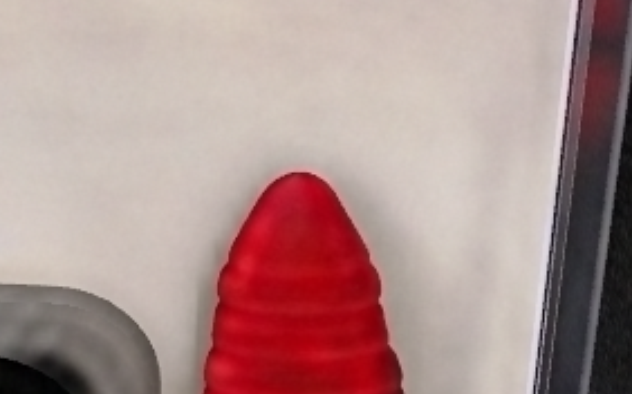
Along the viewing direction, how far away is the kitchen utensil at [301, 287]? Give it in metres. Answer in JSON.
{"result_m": 0.156}
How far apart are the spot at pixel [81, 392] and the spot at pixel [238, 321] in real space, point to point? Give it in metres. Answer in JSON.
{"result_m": 0.025}
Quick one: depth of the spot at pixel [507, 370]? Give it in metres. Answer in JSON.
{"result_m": 0.177}
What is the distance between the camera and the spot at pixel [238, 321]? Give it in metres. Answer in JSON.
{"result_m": 0.158}
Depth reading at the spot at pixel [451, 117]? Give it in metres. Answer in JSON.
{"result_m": 0.166}
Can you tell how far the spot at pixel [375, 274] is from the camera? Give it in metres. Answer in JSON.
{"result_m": 0.162}
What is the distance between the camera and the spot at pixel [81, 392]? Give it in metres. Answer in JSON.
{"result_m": 0.169}
